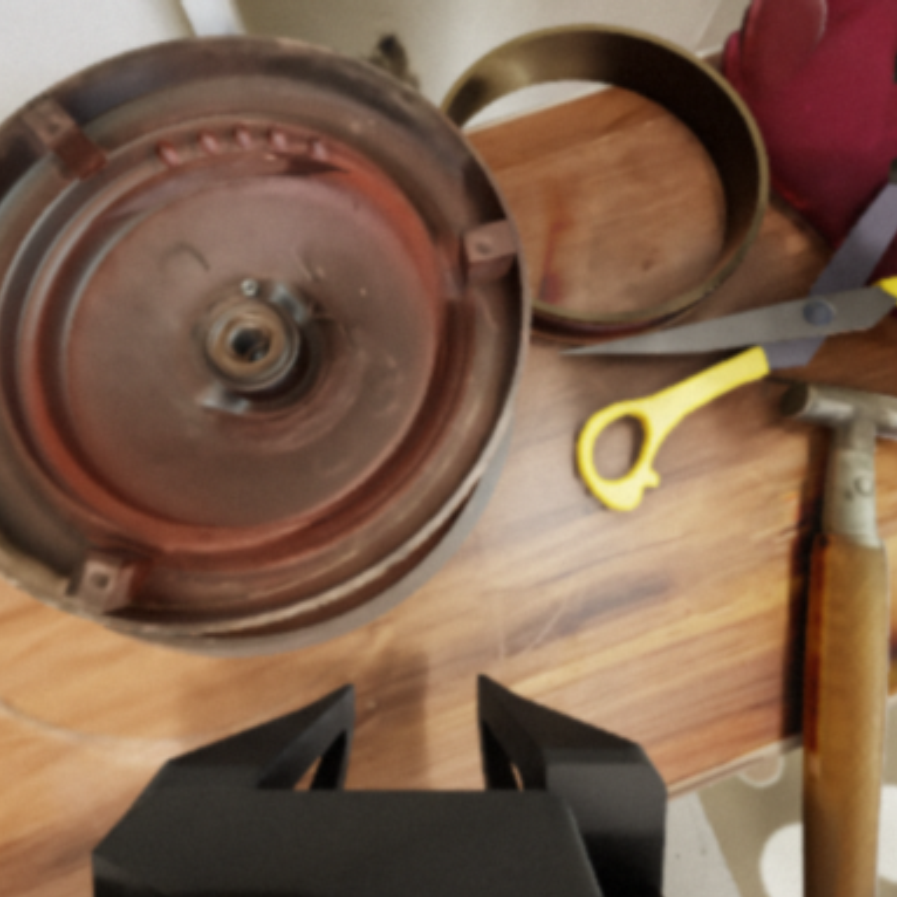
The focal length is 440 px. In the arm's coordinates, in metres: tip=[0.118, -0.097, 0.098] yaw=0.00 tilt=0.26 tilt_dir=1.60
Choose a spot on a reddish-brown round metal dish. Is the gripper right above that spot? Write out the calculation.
Reddish-brown round metal dish: at (211, 507)
Spot straight below the gripper: (421, 648)
Offset right in the picture ≈ -0.086 m
Offset up in the picture ≈ 0.066 m
Picture right, in the arm's axes = (cos(yaw), sin(yaw)) = (cos(0.00), sin(0.00)) = (1.000, 0.000)
Picture up, in the arm's axes = (-sin(yaw), cos(yaw)) = (0.000, 1.000)
Move = offset right · picture right + offset up · picture up = -0.086 · (1.000, 0.000) + 0.066 · (0.000, 1.000) = (-0.086, 0.066) m
Goal = tip + move = (0.118, -0.097) + (-0.086, 0.066) = (0.032, -0.031) m
Length of the move = √((-0.086)² + 0.066²) = 0.108 m
Lined up (within 0.02 m)? 0.108 ≥ 0.02, so no
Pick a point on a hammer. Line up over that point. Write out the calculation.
Hammer: at (851, 834)
Spot straight below the gripper: (421, 648)
Offset right in the picture ≈ 0.175 m
Offset up in the picture ≈ -0.065 m
Picture right, in the arm's axes = (cos(yaw), sin(yaw)) = (cos(0.00), sin(0.00)) = (1.000, 0.000)
Picture up, in the arm's axes = (-sin(yaw), cos(yaw)) = (0.000, 1.000)
Move = offset right · picture right + offset up · picture up = 0.175 · (1.000, 0.000) + (-0.065) · (0.000, 1.000) = (0.175, -0.065) m
Goal = tip + move = (0.118, -0.097) + (0.175, -0.065) = (0.293, -0.162) m
Length of the move = √(0.175² + (-0.065)²) = 0.187 m
Lined up before moving (within 0.02 m)? 0.187 ≥ 0.02, so no
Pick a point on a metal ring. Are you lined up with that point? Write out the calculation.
Metal ring: at (694, 85)
Spot straight below the gripper: (421, 648)
Offset right in the picture ≈ 0.152 m
Offset up in the picture ≈ 0.304 m
Picture right, in the arm's axes = (cos(yaw), sin(yaw)) = (cos(0.00), sin(0.00)) = (1.000, 0.000)
Picture up, in the arm's axes = (-sin(yaw), cos(yaw)) = (0.000, 1.000)
Move = offset right · picture right + offset up · picture up = 0.152 · (1.000, 0.000) + 0.304 · (0.000, 1.000) = (0.152, 0.304) m
Goal = tip + move = (0.118, -0.097) + (0.152, 0.304) = (0.270, 0.207) m
Length of the move = √(0.152² + 0.304²) = 0.340 m
Lined up (within 0.02 m)? 0.340 ≥ 0.02, so no
